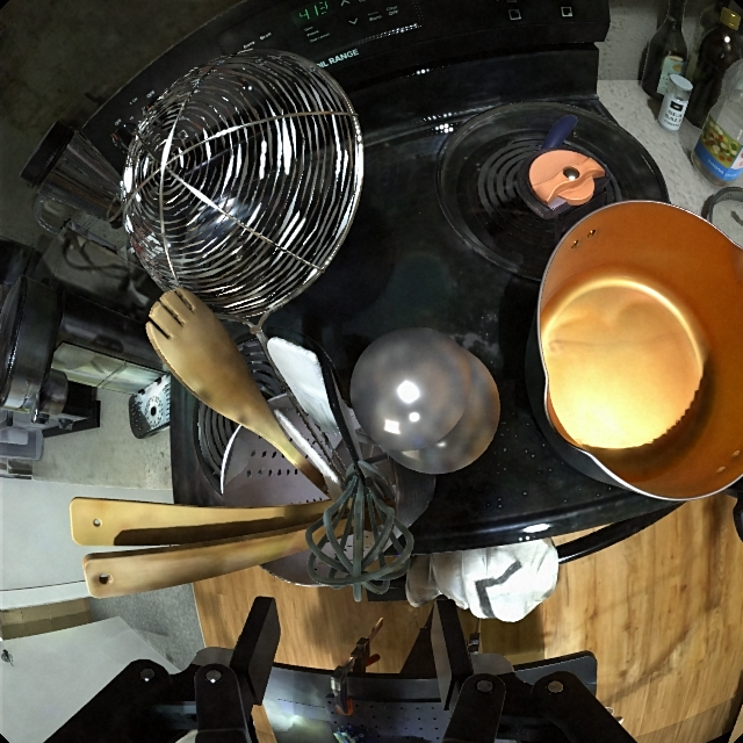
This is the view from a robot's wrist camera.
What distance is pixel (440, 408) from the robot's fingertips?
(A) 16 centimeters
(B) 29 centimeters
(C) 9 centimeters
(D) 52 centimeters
(C) 9 centimeters

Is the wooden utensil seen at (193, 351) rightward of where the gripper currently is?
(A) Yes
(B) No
(B) No

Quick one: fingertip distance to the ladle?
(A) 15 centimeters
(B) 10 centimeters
(B) 10 centimeters

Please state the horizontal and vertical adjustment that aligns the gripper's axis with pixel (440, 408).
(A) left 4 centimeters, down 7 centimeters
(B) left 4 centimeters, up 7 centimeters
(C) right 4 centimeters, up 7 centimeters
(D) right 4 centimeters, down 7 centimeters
(C) right 4 centimeters, up 7 centimeters

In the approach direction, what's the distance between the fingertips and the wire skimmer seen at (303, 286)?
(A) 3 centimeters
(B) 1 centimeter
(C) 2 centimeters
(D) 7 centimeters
(D) 7 centimeters

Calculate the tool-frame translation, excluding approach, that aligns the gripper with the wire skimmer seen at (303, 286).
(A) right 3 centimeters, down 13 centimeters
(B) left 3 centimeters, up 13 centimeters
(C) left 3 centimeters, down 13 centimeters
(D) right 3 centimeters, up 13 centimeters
(B) left 3 centimeters, up 13 centimeters

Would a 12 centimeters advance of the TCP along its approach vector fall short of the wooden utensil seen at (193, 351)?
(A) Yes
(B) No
(B) No

